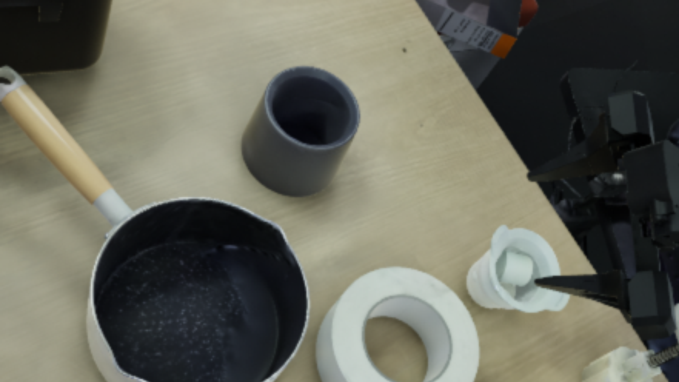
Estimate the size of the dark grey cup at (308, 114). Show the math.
Actual size ≈ 11.9 cm
Edges: (271, 190), (330, 72)
Size in the image = √((330 − 271)² + (190 − 72)²) = 132 px
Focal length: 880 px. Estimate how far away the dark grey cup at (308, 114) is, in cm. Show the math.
Distance from the camera = focal length × actual size / size in the image = 880 × 11.9 / 132 = 79.3 cm
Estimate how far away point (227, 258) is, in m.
0.77
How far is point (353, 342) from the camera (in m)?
0.73
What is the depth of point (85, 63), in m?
0.77
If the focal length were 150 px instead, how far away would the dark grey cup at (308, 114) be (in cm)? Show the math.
Distance from the camera = focal length × actual size / size in the image = 150 × 11.9 / 132 = 13.5 cm
